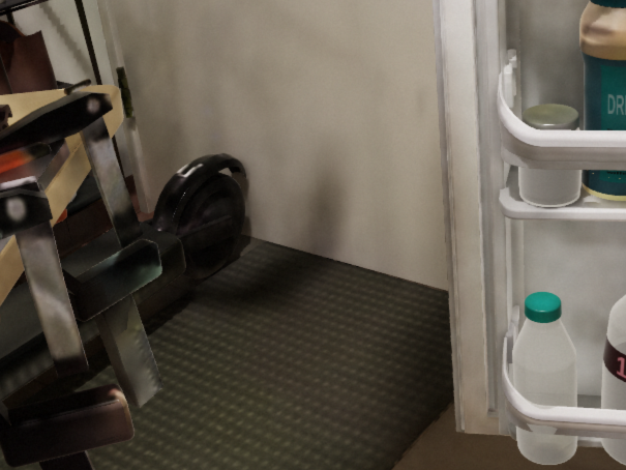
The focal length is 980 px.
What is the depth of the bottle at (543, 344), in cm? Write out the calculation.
Actual span ≈ 13.8 cm
Edge pixels: (541, 292), (546, 408)
Span in the image = √((546 - 541)² + (408 - 292)²) = 116 px
Distance from the camera = focal length × actual span / span in the image = 980 × 13.8 / 116 = 116.6 cm
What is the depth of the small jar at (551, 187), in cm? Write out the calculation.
Actual span ≈ 6.5 cm
Edge pixels: (519, 186), (580, 189)
Span in the image = √((580 - 519)² + (189 - 186)²) = 61 px
Distance from the camera = focal length × actual span / span in the image = 980 × 6.5 / 61 = 104.4 cm
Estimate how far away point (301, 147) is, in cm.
194.3
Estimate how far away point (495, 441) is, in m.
1.467
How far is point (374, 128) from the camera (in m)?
1.812
